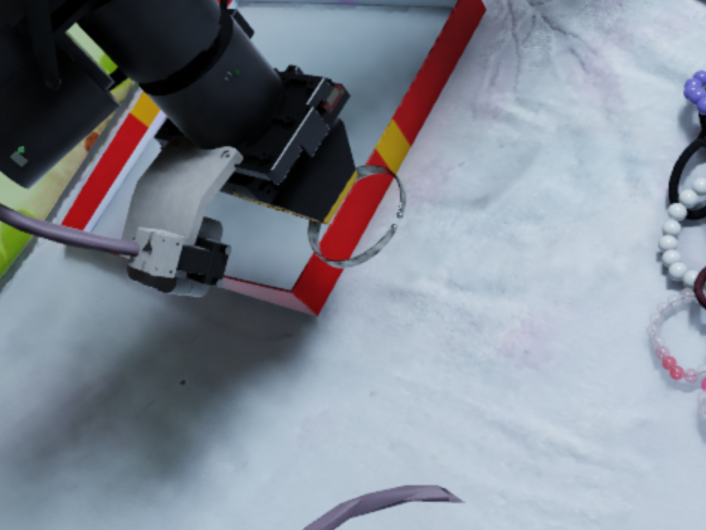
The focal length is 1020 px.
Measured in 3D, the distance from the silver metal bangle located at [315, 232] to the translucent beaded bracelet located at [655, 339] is 19.5 centimeters.
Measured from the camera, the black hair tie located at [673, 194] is 57.4 centimeters away.
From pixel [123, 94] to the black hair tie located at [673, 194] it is 51.7 centimeters.
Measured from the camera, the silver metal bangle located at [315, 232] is 58.8 centimeters away.
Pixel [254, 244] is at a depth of 72.8 centimeters.
